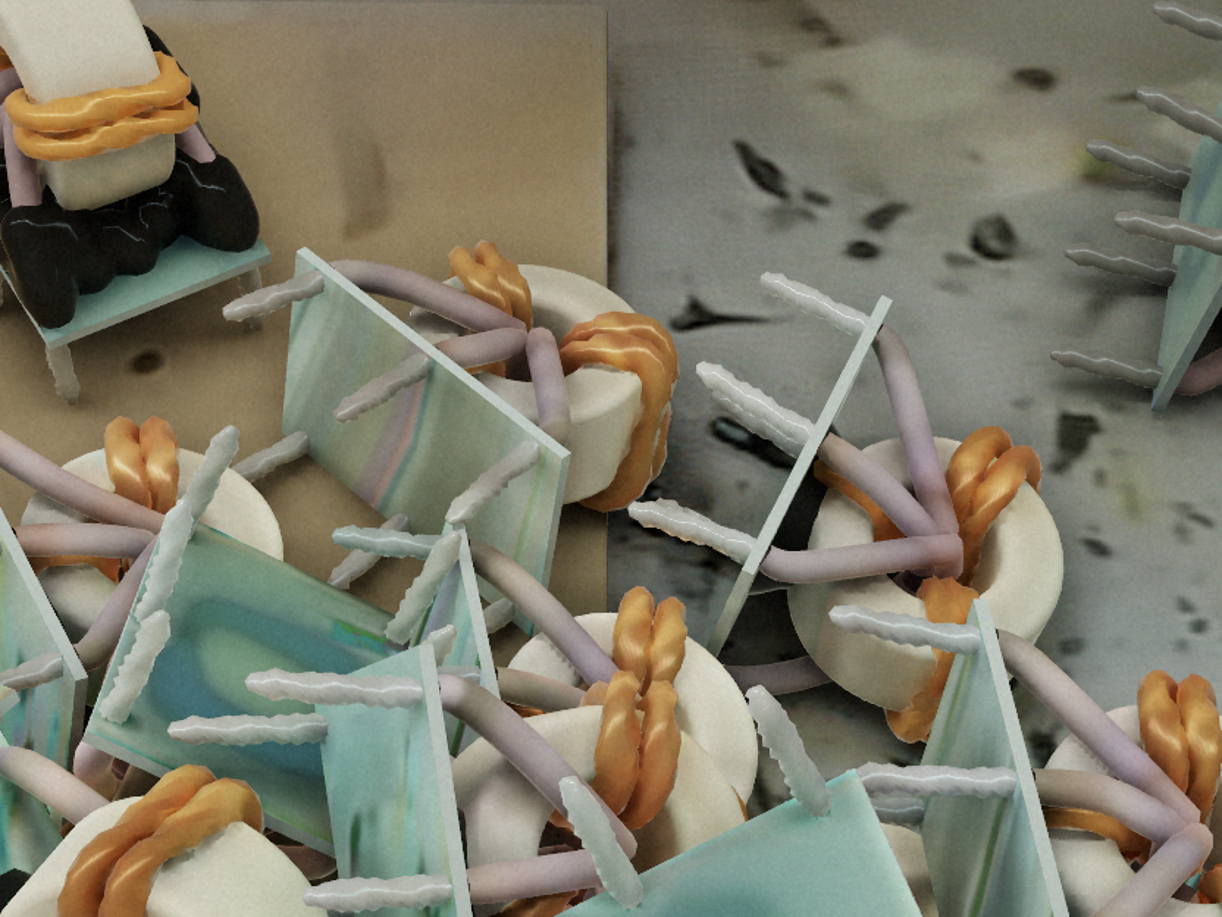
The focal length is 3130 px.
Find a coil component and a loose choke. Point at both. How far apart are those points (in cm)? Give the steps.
Coil component: pixel (58, 152), depth ≈ 30.5 cm
Loose choke: pixel (481, 362), depth ≈ 30.5 cm
Difference in the image plane ≈ 4.6 cm
Depth difference = 30.5 − 30.5 = 0.0 cm
Straight-line distance = √(difference in the image plane² + depth difference²) = √(4.6² + 0.0²) = 4.6 cm
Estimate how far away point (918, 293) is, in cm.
34.2
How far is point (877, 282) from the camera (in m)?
0.34
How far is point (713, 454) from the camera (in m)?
0.33
